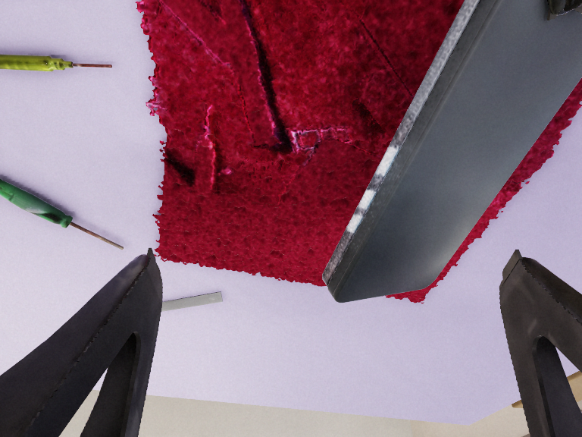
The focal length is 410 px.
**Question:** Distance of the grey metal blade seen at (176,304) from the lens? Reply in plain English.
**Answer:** In camera coordinates, the grey metal blade seen at (176,304) has a depth of 16.1 inches.

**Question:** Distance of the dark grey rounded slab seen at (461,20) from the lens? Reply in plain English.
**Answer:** In camera coordinates, the dark grey rounded slab seen at (461,20) has a depth of 5.1 inches.

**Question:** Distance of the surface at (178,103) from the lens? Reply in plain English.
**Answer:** In camera coordinates, the surface at (178,103) has a depth of 10.1 inches.

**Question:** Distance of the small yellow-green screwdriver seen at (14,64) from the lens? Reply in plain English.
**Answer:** In camera coordinates, the small yellow-green screwdriver seen at (14,64) has a depth of 9.2 inches.

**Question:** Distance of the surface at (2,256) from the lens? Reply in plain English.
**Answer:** In camera coordinates, the surface at (2,256) has a depth of 14.2 inches.

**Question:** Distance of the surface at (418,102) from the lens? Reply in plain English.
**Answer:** In camera coordinates, the surface at (418,102) has a depth of 5.7 inches.

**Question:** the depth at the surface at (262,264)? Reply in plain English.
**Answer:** The z-distance from the camera to the surface at (262,264) is 14.4 inches.

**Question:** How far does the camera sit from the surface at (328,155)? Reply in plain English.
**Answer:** The surface at (328,155) has a depth from the camera of 11.2 inches.

